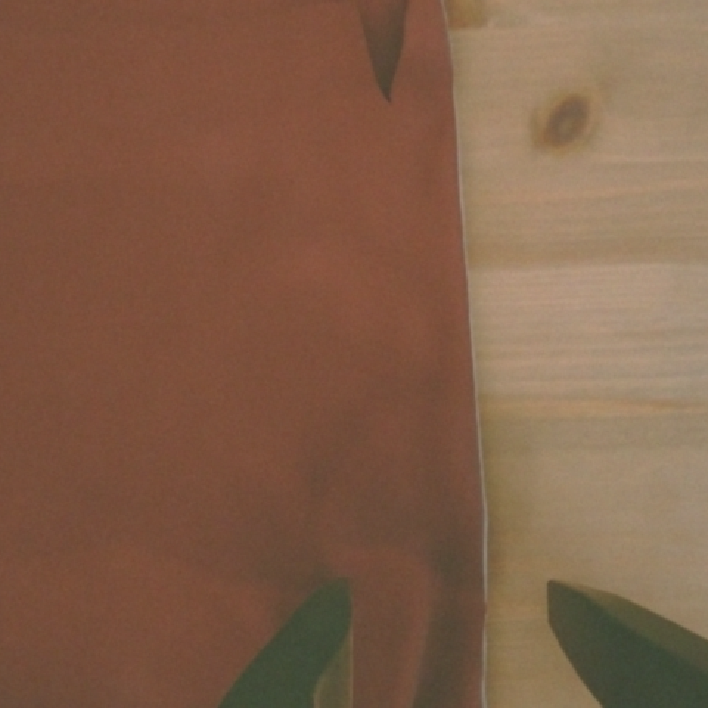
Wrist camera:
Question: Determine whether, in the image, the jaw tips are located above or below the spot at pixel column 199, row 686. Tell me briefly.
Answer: The jaw tips appear above the spot at pixel column 199, row 686 in the image.

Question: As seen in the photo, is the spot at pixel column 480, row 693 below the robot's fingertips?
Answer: Yes.

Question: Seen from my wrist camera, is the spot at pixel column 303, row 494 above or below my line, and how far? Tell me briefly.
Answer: That's 0.027 metres up, gripper frame.

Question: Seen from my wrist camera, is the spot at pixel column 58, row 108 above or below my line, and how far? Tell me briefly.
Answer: That's 0.152 metres up, gripper frame.

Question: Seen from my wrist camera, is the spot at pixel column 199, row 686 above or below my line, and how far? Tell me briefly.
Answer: That's 0.033 metres down, gripper frame.

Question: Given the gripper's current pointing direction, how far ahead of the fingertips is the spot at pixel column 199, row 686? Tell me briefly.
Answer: About 0.021 metres, forward only.

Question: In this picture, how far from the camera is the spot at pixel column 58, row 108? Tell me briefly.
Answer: Approximately 0.168 metres.

